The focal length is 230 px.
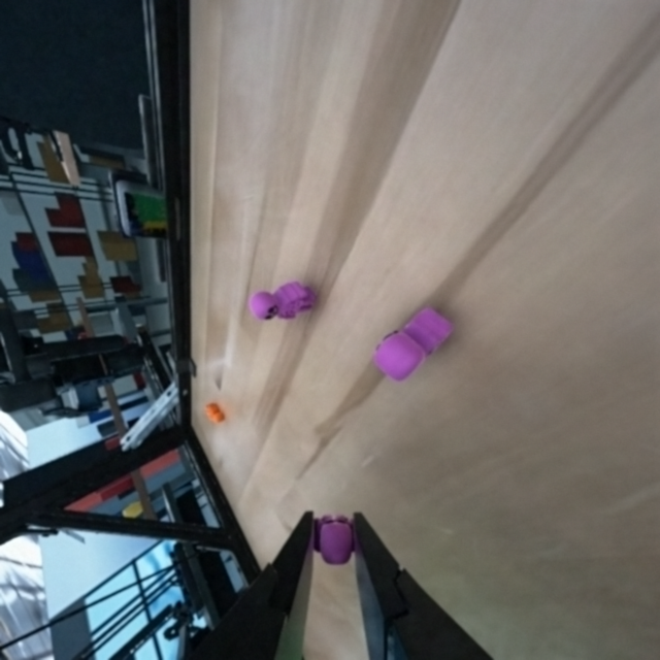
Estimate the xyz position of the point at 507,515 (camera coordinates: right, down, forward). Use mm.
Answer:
(66, 68, 85)

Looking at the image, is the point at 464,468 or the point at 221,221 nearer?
the point at 464,468

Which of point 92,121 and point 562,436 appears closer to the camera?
point 562,436

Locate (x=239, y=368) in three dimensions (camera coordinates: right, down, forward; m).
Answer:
(-0.089, 0.038, 0.228)

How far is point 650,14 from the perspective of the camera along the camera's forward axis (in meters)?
0.044

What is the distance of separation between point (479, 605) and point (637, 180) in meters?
0.164

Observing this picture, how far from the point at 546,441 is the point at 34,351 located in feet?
2.002

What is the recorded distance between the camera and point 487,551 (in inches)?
3.70

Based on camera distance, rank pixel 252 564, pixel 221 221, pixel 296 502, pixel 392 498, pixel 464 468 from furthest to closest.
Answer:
1. pixel 252 564
2. pixel 296 502
3. pixel 221 221
4. pixel 392 498
5. pixel 464 468

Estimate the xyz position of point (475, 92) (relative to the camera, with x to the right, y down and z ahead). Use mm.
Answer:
(40, -66, 64)

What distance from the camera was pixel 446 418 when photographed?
9.2cm

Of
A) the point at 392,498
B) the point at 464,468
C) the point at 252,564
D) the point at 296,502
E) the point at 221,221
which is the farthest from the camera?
the point at 252,564

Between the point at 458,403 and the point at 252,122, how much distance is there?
0.581 ft

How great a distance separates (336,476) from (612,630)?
0.119 m

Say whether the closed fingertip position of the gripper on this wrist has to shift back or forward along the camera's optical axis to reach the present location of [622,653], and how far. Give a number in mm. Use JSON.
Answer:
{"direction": "back", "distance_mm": 34}

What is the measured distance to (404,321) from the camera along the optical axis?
95 millimetres

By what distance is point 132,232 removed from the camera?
0.203 metres

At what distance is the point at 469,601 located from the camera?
0.106 meters

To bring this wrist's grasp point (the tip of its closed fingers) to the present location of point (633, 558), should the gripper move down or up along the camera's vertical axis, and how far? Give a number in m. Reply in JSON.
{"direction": "up", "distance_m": 0.025}

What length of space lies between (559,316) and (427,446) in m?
0.070

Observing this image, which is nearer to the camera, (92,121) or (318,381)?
(318,381)

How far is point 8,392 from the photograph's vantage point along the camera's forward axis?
1.026 ft

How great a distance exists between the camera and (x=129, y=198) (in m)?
0.187

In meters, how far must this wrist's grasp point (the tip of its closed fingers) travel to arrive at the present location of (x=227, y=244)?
0.195

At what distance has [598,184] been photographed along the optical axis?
5.3 cm

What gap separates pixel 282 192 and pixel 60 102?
1223mm

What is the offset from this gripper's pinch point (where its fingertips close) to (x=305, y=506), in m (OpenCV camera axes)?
(-0.024, 0.065, 0.094)
